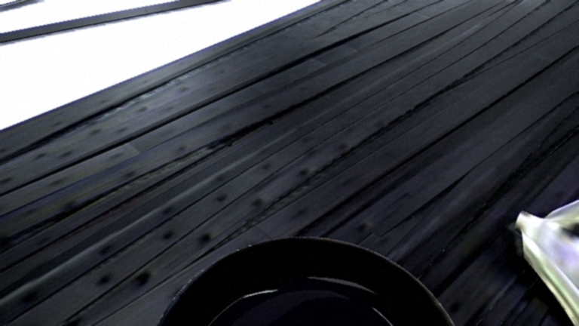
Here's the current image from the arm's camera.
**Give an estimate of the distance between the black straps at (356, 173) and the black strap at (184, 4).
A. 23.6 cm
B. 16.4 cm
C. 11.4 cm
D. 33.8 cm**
A. 23.6 cm

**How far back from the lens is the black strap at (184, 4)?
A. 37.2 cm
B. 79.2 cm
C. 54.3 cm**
A. 37.2 cm

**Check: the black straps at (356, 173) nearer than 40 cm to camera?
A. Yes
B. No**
A. Yes

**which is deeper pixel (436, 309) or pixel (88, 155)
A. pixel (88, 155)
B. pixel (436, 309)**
A. pixel (88, 155)

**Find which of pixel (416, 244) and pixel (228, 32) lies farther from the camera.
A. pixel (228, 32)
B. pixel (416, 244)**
A. pixel (228, 32)

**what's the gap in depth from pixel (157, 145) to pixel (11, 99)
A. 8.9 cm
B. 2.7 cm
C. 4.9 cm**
C. 4.9 cm

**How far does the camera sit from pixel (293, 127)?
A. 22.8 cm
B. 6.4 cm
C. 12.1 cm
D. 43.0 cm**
A. 22.8 cm

